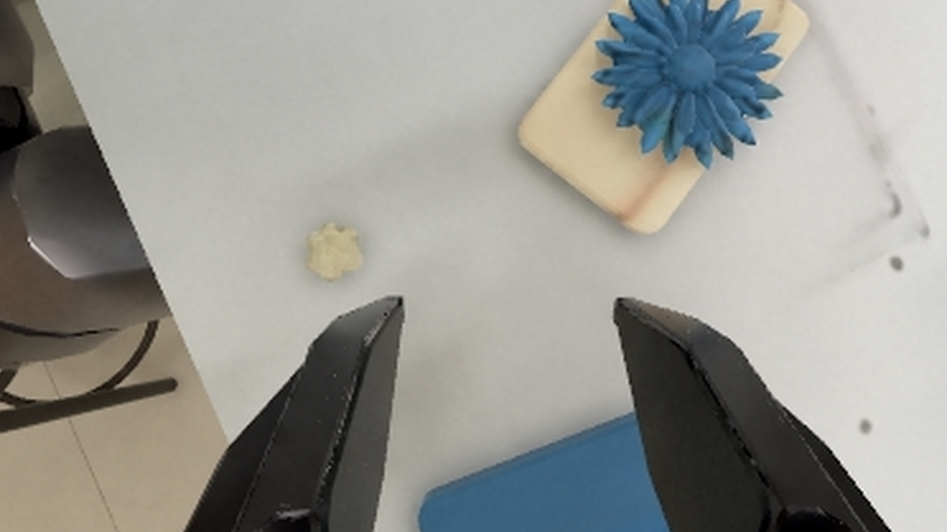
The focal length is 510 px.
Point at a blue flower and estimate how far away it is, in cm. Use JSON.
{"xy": [680, 47], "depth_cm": 15.3}
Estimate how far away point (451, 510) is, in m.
0.150
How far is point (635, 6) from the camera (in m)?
0.154
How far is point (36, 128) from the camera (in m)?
0.241
